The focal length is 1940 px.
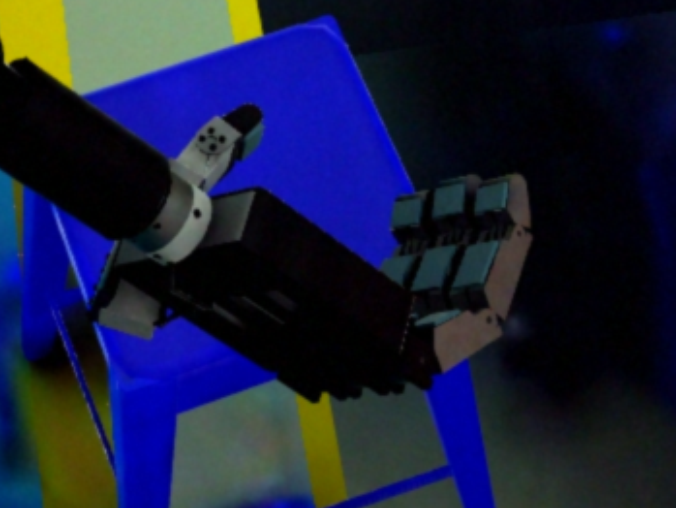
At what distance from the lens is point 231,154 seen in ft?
3.613

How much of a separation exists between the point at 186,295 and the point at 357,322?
0.284ft

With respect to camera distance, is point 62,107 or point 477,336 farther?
point 477,336

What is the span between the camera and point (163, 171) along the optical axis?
36.73 inches

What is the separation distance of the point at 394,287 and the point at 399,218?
0.145 m

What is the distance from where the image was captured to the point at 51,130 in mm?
888

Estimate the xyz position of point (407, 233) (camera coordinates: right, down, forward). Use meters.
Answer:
(0.041, -0.012, 1.139)

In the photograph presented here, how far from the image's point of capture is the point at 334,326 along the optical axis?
3.241 feet

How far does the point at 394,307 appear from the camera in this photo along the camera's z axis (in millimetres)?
998

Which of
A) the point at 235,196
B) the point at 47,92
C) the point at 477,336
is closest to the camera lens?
the point at 47,92

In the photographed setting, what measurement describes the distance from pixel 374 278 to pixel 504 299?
10.8 cm

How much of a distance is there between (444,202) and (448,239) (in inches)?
0.84

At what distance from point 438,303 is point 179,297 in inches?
6.35

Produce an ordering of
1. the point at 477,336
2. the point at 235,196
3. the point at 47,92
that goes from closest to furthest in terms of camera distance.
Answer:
the point at 47,92 < the point at 235,196 < the point at 477,336

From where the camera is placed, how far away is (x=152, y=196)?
926 millimetres

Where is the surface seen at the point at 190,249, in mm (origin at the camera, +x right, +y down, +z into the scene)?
(-72, -2, 952)

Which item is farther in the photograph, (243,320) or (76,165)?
(243,320)

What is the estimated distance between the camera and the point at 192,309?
1009mm

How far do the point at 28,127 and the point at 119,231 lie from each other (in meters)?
0.070

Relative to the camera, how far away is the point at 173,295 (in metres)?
1.005

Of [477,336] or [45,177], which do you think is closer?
[45,177]

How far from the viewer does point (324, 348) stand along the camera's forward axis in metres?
1.016

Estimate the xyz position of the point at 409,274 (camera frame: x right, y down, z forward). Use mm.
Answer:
(41, 12, 1114)
